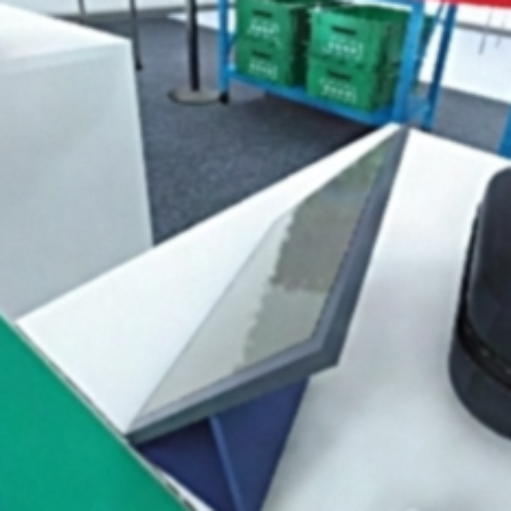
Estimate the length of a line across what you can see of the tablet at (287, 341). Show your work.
Real span ~ 17.8 cm
Edges: (184, 488), (392, 194)
Span in the image = sqrt((392 - 184)**2 + (488 - 194)**2) = 360 px
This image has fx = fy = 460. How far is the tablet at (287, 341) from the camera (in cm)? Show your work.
Depth = focal length * real span / span in the image = 460 * 17.8 / 360 = 22.7 cm
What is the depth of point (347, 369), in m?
0.29
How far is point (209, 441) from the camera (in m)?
0.24
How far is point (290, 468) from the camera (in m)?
0.23
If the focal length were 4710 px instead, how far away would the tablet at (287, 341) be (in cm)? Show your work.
Depth = focal length * real span / span in the image = 4710 * 17.8 / 360 = 232.9 cm
